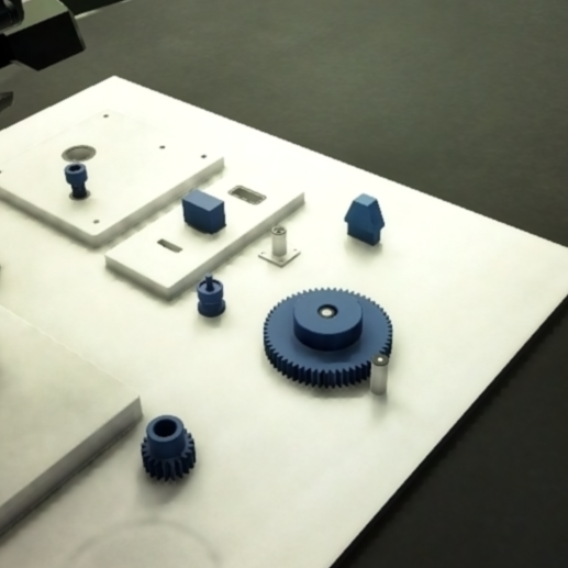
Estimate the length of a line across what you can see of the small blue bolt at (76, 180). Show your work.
Actual span: about 2.2 cm
Endpoints: (73, 162), (80, 198)
Apparent span = sqrt((80 - 73)^2 + (198 - 162)^2) = 37 px
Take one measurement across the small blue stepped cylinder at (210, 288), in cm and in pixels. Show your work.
Actual span: about 2.3 cm
Endpoints: (209, 273), (212, 317)
Apparent span = sqrt((212 - 209)^2 + (317 - 273)^2) = 44 px
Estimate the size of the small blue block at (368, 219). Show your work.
Actual span: about 2.2 cm
Endpoints: (348, 210), (384, 226)
Apparent span = sqrt((384 - 348)^2 + (226 - 210)^2) = 39 px
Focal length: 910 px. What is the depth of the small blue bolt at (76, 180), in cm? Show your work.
Distance = focal length * actual span / apparent span = 910 * 2.2 / 37 = 54.1 cm
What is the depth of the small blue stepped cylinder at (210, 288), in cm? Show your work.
Distance = focal length * actual span / apparent span = 910 * 2.3 / 44 = 47.6 cm
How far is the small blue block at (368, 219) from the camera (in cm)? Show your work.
Distance = focal length * actual span / apparent span = 910 * 2.2 / 39 = 51.3 cm
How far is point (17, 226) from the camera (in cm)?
53.5
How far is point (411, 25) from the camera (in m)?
0.765
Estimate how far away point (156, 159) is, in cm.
57.4
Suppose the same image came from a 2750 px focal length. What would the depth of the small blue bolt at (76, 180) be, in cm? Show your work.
Distance = focal length * actual span / apparent span = 2750 * 2.2 / 37 = 163.5 cm
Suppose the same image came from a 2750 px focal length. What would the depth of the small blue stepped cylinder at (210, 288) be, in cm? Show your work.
Distance = focal length * actual span / apparent span = 2750 * 2.3 / 44 = 143.7 cm
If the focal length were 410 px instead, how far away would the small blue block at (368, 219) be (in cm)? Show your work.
Distance = focal length * actual span / apparent span = 410 * 2.2 / 39 = 23.1 cm
